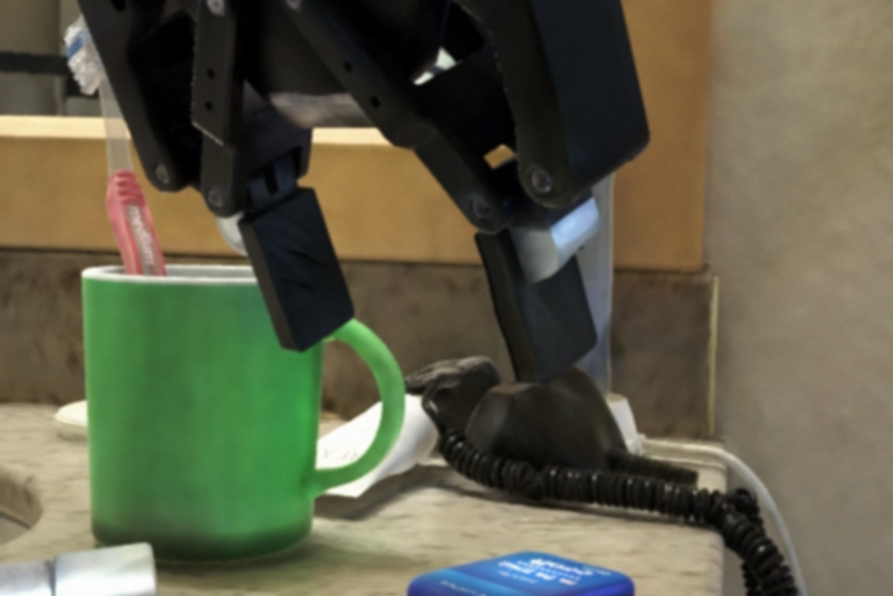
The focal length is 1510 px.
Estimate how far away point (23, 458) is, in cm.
62.1
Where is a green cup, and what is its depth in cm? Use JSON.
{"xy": [236, 412], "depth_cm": 45.1}
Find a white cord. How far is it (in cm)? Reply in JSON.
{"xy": [694, 449], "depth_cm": 65.1}
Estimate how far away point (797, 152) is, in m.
0.72
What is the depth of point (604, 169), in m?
0.29
